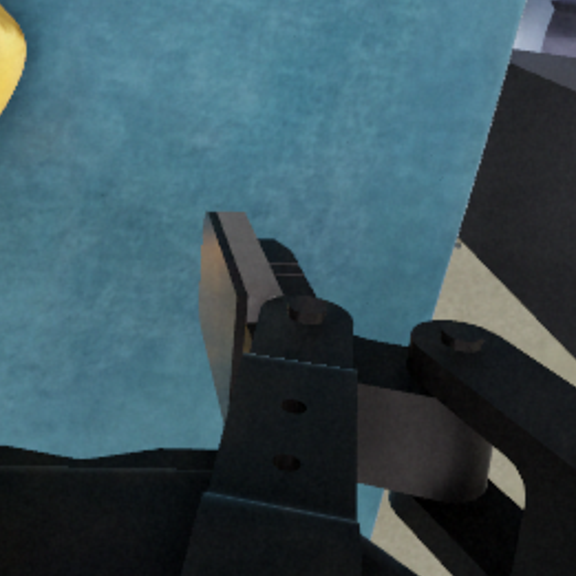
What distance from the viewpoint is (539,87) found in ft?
1.99

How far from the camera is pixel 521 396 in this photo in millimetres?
107

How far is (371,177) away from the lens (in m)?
0.42

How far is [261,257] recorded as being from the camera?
0.14 m

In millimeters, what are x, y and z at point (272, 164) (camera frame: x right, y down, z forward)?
(-7, -57, 407)

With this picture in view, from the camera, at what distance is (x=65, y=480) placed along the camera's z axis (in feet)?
0.28

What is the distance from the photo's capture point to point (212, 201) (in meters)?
0.41

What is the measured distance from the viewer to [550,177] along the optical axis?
0.59m

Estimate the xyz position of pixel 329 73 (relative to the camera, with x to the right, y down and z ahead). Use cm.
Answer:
(1.9, -9.6, 39.4)

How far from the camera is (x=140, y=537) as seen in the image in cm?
7.9

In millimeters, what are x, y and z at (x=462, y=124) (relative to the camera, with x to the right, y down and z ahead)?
(78, -76, 414)

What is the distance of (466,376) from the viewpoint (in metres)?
0.11

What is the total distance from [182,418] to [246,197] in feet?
0.39
